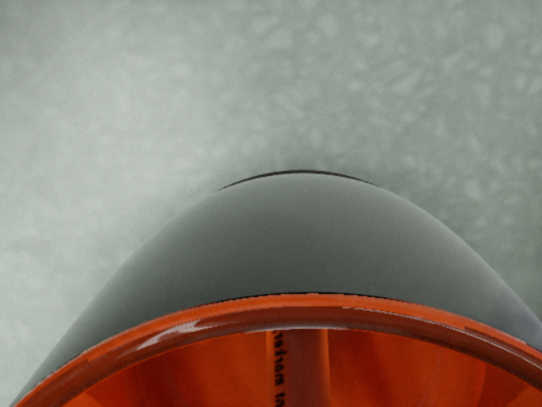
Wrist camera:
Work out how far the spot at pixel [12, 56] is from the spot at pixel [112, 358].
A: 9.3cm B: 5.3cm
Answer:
A
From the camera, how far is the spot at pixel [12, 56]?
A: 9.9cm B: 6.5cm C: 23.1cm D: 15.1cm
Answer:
D
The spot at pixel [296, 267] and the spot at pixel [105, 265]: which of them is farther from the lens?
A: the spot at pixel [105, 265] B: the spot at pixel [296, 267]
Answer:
A
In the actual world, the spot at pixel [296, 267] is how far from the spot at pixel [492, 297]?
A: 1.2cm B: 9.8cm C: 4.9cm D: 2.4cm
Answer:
D
